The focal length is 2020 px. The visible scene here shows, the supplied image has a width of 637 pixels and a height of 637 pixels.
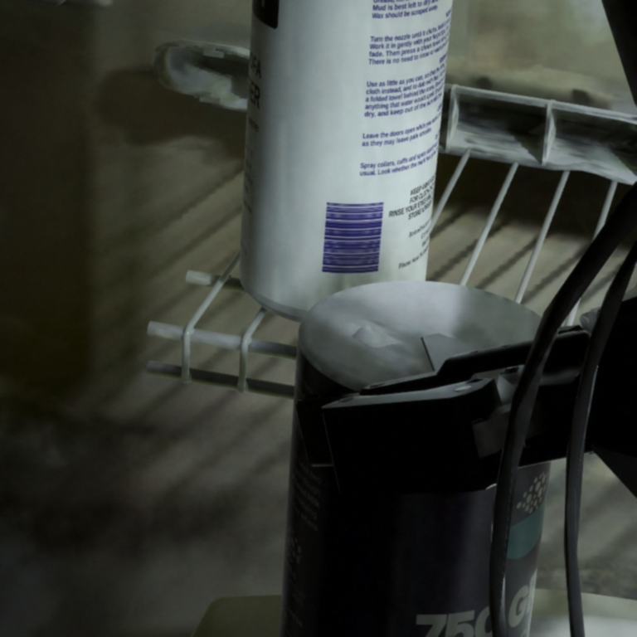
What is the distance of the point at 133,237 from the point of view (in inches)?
47.49

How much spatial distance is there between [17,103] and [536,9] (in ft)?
1.029

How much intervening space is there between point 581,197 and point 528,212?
0.104 feet

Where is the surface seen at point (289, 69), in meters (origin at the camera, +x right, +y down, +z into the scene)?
(-0.011, -0.098, 0.796)

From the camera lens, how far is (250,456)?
4.103 feet

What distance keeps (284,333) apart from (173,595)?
212mm

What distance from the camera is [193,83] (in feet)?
3.530

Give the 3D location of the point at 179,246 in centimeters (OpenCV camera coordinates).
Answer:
(-8.2, -4.3, 120.1)

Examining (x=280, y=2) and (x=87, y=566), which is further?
(x=87, y=566)

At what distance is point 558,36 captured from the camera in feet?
3.565

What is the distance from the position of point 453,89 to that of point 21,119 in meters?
0.298

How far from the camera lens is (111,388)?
1.255 m

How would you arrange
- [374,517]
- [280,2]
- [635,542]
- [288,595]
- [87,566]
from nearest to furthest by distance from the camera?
[374,517] < [288,595] < [280,2] < [635,542] < [87,566]

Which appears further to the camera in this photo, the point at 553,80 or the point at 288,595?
the point at 553,80

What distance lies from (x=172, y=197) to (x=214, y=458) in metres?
0.174

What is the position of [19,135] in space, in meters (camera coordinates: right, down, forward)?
(-0.177, -0.108, 1.196)

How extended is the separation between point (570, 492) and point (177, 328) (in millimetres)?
466

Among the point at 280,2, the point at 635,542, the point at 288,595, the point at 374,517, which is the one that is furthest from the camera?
the point at 635,542

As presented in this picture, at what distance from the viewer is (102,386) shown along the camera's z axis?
125.6 cm

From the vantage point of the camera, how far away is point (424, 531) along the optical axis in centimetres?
62.4

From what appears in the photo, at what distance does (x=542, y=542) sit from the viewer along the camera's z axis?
1.223 m

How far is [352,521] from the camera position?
2.068ft
